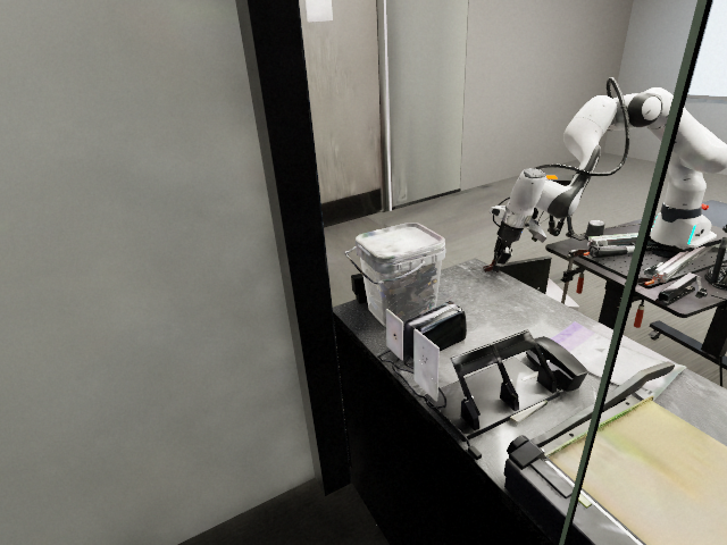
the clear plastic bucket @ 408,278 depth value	1.26 m.
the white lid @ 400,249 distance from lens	1.26 m.
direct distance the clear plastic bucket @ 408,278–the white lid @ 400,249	0.09 m.
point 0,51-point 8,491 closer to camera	Point 0,51.
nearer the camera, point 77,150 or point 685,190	Point 77,150.
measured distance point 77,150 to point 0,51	0.23 m.
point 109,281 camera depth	1.15 m.
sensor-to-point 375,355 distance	1.22 m.
